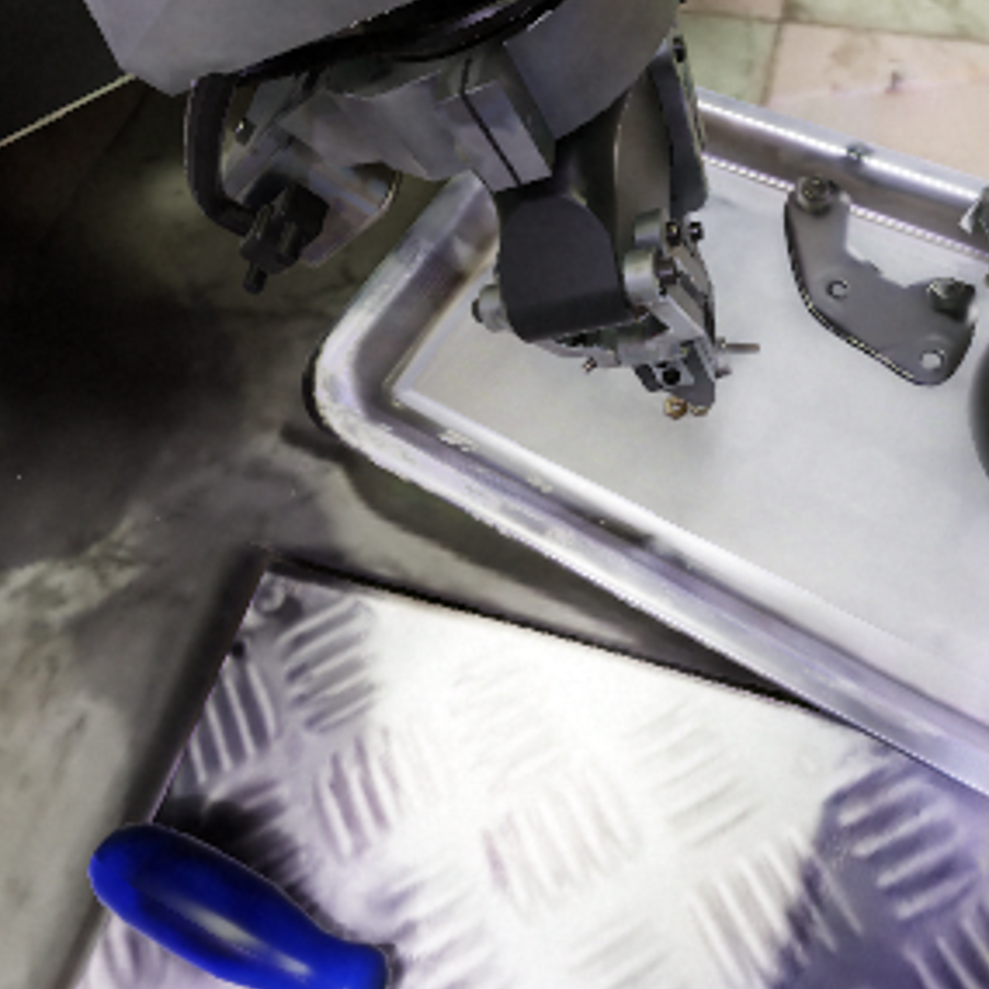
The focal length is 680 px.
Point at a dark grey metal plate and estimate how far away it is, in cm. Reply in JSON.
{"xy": [921, 331], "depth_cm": 25.5}
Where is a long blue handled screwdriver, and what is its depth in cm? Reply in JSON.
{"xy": [140, 890], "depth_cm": 18.7}
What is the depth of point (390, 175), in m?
0.145
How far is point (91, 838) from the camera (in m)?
0.219
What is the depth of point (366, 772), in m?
0.219
